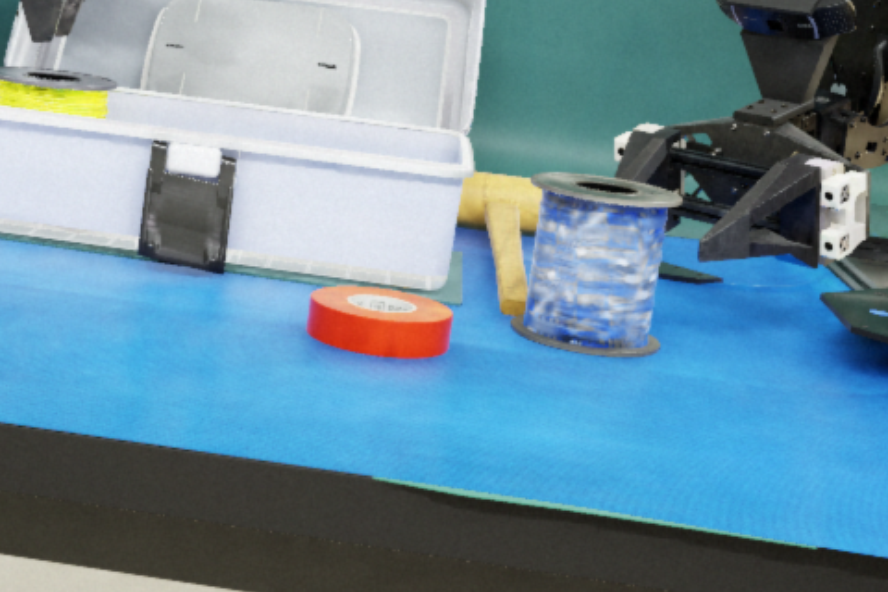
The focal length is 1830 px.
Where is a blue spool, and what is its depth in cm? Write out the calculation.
Location: (578, 226)
Edge pixels: (533, 256), (658, 274)
Size in the image = sqrt((658 - 533)**2 + (274 - 256)**2) = 126 px
Real size ~ 6.7 cm
Distance from the camera = focal length * real size / size in the image = 1830 * 6.7 / 126 = 97.3 cm
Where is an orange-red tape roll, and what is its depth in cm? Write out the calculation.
Location: (396, 322)
Edge pixels: (309, 313), (451, 331)
Size in the image = sqrt((451 - 309)**2 + (331 - 313)**2) = 143 px
Real size ~ 7.2 cm
Distance from the camera = focal length * real size / size in the image = 1830 * 7.2 / 143 = 92.1 cm
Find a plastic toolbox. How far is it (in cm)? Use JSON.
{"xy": [254, 158], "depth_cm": 104.4}
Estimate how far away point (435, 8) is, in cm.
136.2
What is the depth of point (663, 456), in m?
0.789
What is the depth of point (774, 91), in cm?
109.5
